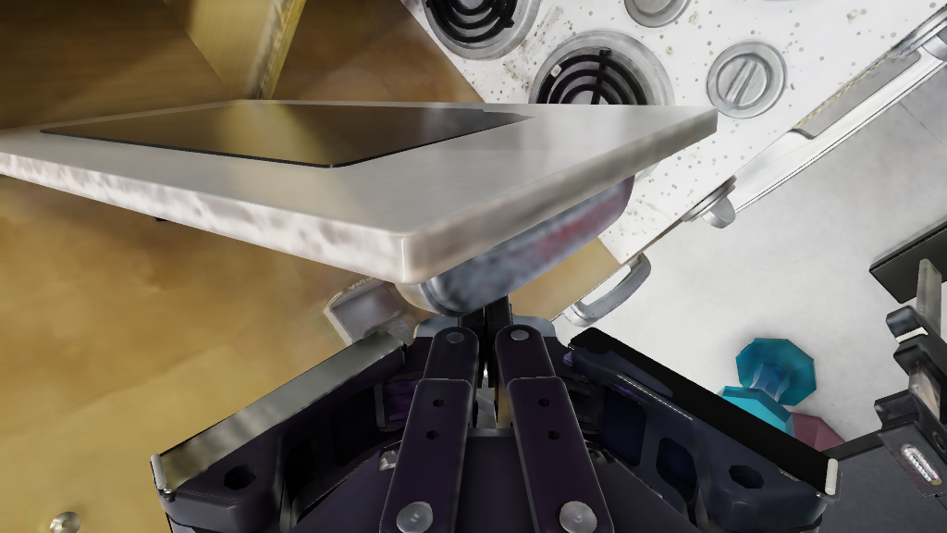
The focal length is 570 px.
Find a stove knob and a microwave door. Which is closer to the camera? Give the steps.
Stove knob: pixel (746, 79), depth: about 39.7 cm
Microwave door: pixel (338, 166), depth: about 14.0 cm
Compare the depths: 14.0 < 39.7
Answer: microwave door
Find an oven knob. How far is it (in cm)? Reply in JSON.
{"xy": [723, 210], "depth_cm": 50.5}
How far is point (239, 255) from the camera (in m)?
0.330
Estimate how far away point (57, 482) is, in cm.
23.1
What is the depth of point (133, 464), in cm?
24.7
